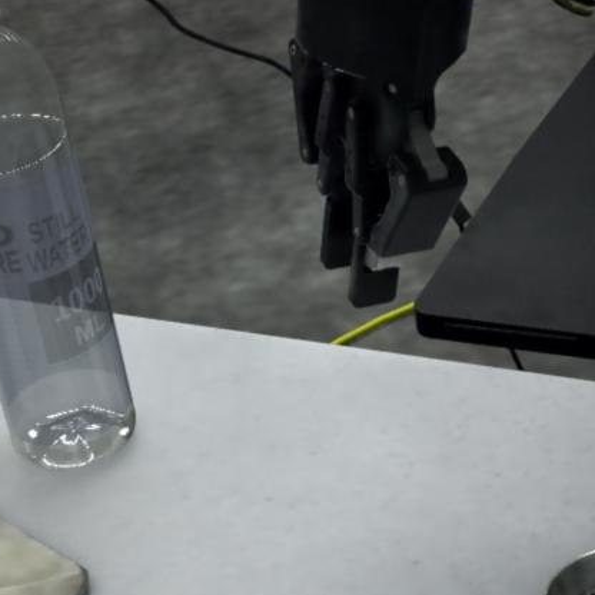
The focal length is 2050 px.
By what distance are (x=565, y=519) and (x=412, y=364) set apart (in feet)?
0.568

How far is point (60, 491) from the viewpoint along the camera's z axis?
3.769 feet

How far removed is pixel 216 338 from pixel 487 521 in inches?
9.95

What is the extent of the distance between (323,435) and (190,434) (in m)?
0.079

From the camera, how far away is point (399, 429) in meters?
1.151

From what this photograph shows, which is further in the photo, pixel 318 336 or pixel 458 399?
pixel 318 336

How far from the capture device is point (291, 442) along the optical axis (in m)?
1.156

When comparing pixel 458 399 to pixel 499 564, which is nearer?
pixel 499 564

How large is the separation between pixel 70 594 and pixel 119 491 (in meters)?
0.093

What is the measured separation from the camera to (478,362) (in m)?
2.687

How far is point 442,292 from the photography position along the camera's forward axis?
130.6cm

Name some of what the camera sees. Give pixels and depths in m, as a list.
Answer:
- water bottle (56, 385): 1.122 m

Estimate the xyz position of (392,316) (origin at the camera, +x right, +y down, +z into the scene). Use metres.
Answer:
(0.130, 0.026, 2.792)

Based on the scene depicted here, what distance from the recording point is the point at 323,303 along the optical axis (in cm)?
285.8

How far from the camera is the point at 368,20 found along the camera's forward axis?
836mm

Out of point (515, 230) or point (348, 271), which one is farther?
point (348, 271)

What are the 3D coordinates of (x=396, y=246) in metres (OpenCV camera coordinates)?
(0.043, -0.022, 0.885)

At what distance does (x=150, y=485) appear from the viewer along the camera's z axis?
114.1cm
